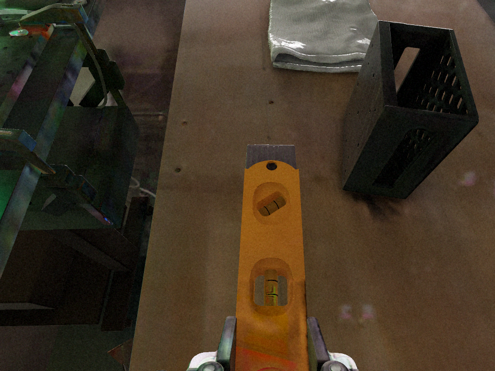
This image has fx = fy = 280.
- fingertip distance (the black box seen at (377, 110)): 20.1 centimeters
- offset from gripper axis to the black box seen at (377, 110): 9.6 centimeters right, 13.9 centimeters up
